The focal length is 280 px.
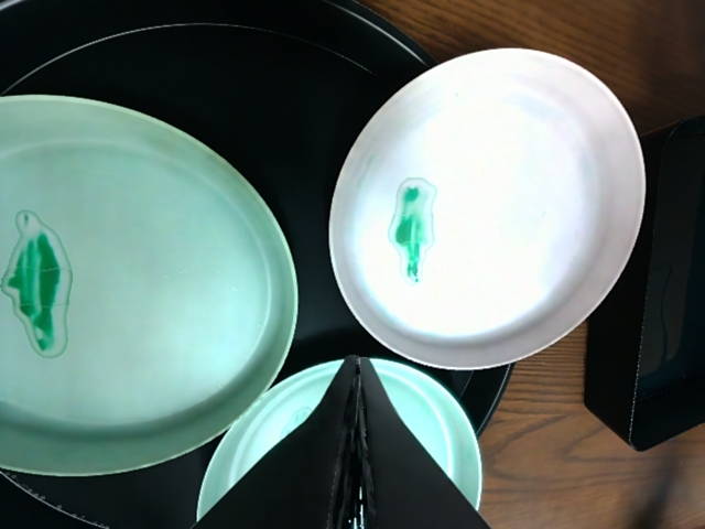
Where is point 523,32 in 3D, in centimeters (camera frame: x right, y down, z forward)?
(11.5, -15.5, 19.0)

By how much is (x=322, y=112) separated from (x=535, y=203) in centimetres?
14.4

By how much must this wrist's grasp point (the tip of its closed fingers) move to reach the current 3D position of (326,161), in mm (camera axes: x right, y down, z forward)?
(-17, -97, 77)

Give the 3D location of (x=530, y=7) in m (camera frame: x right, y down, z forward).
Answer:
(0.118, -0.170, 0.188)

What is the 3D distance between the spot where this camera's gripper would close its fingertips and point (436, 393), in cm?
13.7

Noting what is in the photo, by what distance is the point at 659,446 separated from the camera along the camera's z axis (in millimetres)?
333

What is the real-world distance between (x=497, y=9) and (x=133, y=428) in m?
0.34

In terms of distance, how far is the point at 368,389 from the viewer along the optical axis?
0.07m

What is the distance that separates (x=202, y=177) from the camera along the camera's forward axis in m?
0.15

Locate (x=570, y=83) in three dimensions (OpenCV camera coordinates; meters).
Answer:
(0.115, -0.096, 0.151)

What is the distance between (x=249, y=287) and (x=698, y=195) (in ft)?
1.25

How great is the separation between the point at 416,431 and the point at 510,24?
0.29 metres

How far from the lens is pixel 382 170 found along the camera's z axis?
0.558 feet

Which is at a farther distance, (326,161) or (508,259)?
(508,259)

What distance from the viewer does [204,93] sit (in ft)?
0.49

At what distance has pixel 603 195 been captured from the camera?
0.18 meters

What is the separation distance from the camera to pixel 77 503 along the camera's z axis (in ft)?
0.56

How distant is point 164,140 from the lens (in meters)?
0.14

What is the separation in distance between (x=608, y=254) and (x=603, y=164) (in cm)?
5.6

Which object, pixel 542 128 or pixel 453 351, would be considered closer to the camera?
pixel 542 128

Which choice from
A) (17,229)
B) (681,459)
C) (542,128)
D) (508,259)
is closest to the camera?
(17,229)

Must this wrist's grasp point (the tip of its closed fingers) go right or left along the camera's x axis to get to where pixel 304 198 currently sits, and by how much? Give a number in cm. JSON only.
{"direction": "left", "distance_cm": 3.1}

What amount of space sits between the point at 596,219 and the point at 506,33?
0.14m

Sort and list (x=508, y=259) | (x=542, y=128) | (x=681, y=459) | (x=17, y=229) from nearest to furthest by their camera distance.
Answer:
(x=17, y=229), (x=542, y=128), (x=508, y=259), (x=681, y=459)

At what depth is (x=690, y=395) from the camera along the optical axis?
11.29 inches

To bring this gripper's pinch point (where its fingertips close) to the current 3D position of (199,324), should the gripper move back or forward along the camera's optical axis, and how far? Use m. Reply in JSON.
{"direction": "forward", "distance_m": 0.072}
